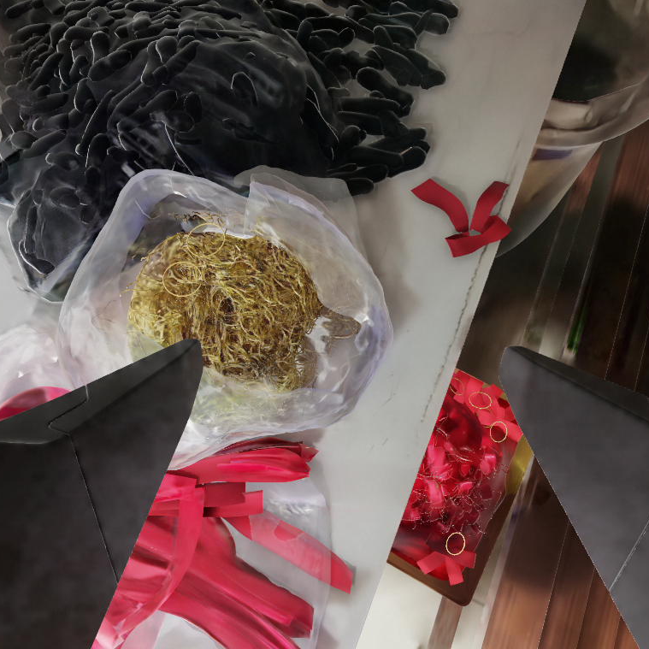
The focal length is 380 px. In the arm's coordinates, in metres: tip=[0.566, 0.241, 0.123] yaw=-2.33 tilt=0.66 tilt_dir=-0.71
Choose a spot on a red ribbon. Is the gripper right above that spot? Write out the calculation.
Red ribbon: pixel (339, 579)
Spot straight below the gripper: (336, 387)
Error right in the image: about 0.005 m
Error up in the image: about -0.145 m
Image right, in the arm's axes = (cos(yaw), sin(yaw)) = (cos(-2.33), sin(-2.33)) = (-0.688, -0.725)
Image up, in the arm's axes = (-sin(yaw), cos(yaw)) = (0.725, -0.688)
Move = error right * image right + error up * image up = 0.005 * (-0.688, -0.725) + (-0.145) * (0.725, -0.688) = (-0.109, 0.096) m
New position = tip + move = (0.566, 0.241) + (-0.109, 0.096) = (0.457, 0.337) m
Length of the move = sqrt((-0.109)^2 + 0.096^2) = 0.145 m
Lined up (within 0.02 m)? 0.145 >= 0.02, so no
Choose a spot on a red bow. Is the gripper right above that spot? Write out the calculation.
Red bow: pixel (465, 244)
Spot straight below the gripper: (336, 387)
Error right in the image: about 0.118 m
Error up in the image: about 0.136 m
Image right, in the arm's axes = (cos(yaw), sin(yaw)) = (cos(-2.33), sin(-2.33)) = (-0.688, -0.725)
Image up, in the arm's axes = (-sin(yaw), cos(yaw)) = (0.725, -0.688)
Move = error right * image right + error up * image up = 0.118 * (-0.688, -0.725) + 0.136 * (0.725, -0.688) = (0.017, -0.179) m
New position = tip + move = (0.566, 0.241) + (0.017, -0.179) = (0.583, 0.062) m
Length of the move = sqrt(0.017^2 + (-0.179)^2) = 0.180 m
Lined up (within 0.02 m)? 0.180 >= 0.02, so no
